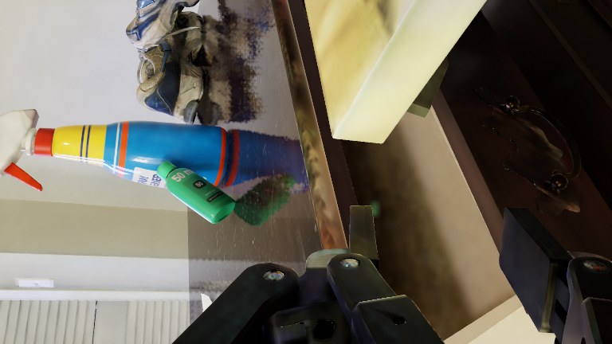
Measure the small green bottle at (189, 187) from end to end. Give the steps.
Actual span ≈ 8.3 cm
Edge pixels: (169, 173), (228, 215)
Span in pixels = √((228 - 169)² + (215 - 173)²) = 72 px
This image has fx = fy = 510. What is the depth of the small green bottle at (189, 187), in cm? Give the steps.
Depth = focal length × actual span / span in pixels = 510 × 8.3 / 72 = 58.8 cm
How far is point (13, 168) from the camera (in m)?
0.572
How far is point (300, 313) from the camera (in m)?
0.117
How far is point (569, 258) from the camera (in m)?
0.129
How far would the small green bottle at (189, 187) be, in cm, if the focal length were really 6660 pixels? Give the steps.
Depth = focal length × actual span / span in pixels = 6660 × 8.3 / 72 = 767.8 cm
